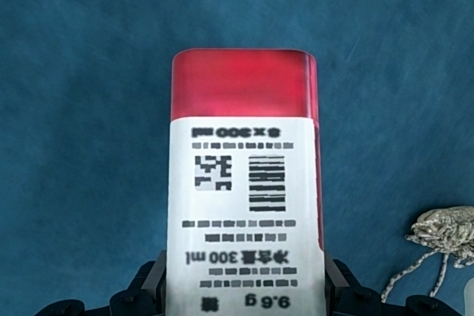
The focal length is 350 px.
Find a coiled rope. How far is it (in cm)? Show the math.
Position in the image: (471, 232)
Opposite edges: (458, 259), (473, 206)
Apparent size = sqrt((473 - 458)**2 + (259 - 206)**2) = 55 px
Physical size ~ 6.3 cm
Distance from the camera = focal length * physical size / apparent size = 350 * 6.3 / 55 = 40.1 cm
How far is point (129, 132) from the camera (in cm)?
21.3
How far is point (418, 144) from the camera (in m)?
0.335
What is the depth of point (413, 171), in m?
0.349
